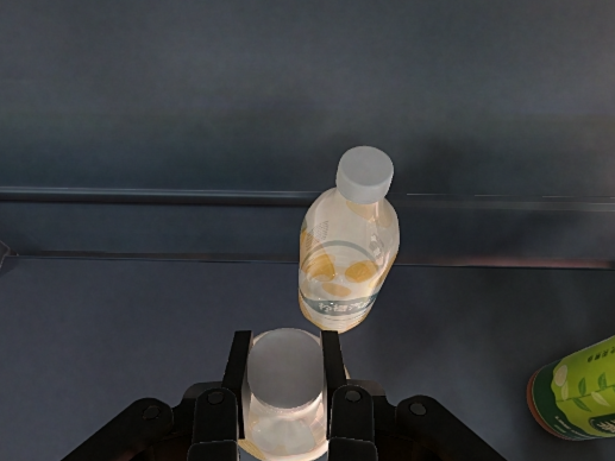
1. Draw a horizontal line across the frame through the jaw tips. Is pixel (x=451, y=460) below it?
Yes
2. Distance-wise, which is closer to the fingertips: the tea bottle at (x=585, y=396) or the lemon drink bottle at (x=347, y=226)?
The lemon drink bottle
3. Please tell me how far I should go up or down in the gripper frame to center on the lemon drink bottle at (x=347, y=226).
2.3 cm up
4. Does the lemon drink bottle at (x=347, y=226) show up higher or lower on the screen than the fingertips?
Higher
